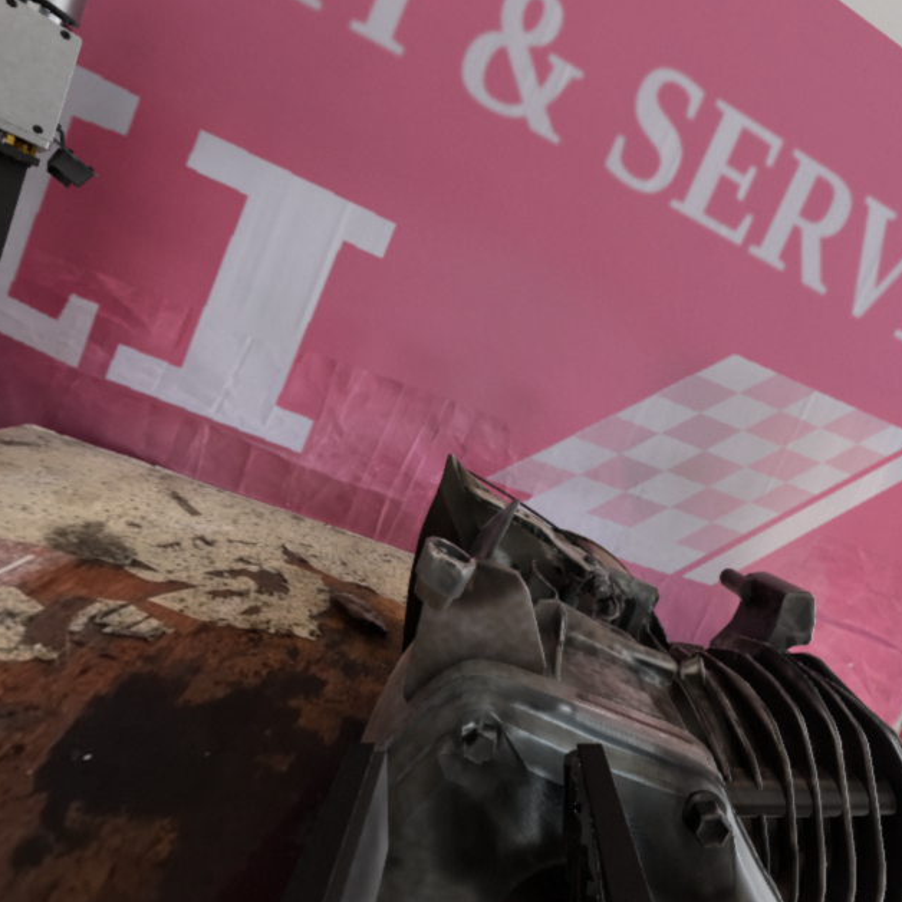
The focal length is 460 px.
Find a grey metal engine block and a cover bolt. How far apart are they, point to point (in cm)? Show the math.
Grey metal engine block: at (799, 793), depth ≈ 17.5 cm
Cover bolt: at (480, 733), depth ≈ 14.6 cm
Offset across the image ≈ 12.8 cm
Depth offset = 17.5 - 14.6 = 2.9 cm
Total distance = √(offset across the image² + depth offset²) = √(12.8² + 2.9²) = 13.1 cm
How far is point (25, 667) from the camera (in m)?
0.264
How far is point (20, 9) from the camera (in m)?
0.307
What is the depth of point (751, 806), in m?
0.174
